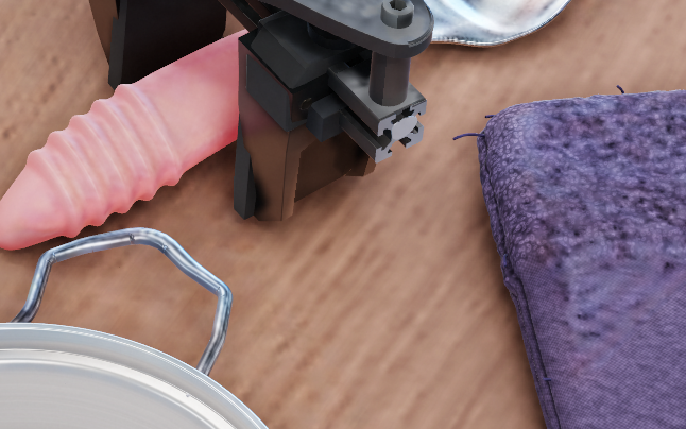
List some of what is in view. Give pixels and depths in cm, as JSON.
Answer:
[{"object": "red handled spoon", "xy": [110, 138], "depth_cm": 58.5}]

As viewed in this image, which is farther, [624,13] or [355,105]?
[624,13]

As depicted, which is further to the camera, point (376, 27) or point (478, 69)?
point (478, 69)

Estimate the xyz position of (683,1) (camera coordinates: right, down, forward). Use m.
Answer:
(0.065, -0.041, 0.635)

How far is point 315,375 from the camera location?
0.57 metres

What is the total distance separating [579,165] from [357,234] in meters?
0.04

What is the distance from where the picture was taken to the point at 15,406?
0.55 metres

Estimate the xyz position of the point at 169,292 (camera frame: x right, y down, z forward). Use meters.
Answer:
(-0.031, 0.014, 0.584)

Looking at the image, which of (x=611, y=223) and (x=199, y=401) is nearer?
(x=199, y=401)

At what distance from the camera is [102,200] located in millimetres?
582

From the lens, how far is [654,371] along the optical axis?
0.56 m

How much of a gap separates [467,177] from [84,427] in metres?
0.10

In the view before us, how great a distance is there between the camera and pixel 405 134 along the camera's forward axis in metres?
0.55

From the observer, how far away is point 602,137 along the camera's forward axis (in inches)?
23.16

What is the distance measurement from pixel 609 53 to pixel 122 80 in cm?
9.3

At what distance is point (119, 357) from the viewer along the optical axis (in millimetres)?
538

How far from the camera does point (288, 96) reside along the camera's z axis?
0.55m

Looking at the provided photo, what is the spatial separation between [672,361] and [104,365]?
97 mm
